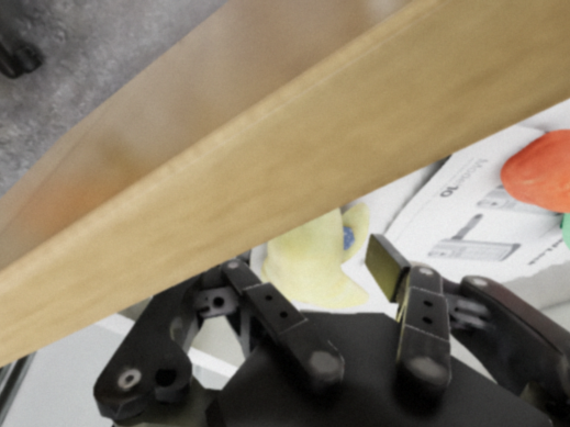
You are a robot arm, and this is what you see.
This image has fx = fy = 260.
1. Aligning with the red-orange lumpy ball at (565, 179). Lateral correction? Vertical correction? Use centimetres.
It needs 14.6 centimeters to the right and 4.0 centimeters up.
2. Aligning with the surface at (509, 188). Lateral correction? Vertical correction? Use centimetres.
It needs 14.1 centimeters to the right and 2.7 centimeters up.
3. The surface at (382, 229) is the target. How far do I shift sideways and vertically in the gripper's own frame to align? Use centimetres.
In the end effector's frame, pointing the fingers straight at the surface at (382, 229) calls for a shift of 7.6 centimeters to the right and 1.9 centimeters down.
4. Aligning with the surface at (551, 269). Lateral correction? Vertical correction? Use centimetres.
It needs 30.8 centimeters to the right and 9.4 centimeters down.
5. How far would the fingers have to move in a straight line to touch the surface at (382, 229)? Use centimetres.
Around 9.9 centimeters, I'd say.
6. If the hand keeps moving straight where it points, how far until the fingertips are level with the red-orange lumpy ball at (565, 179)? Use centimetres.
Around 0.5 centimeters to go.
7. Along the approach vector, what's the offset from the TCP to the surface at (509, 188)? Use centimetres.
About 3.2 centimeters along the axis.
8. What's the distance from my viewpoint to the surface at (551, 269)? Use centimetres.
It's 30.3 centimeters away.
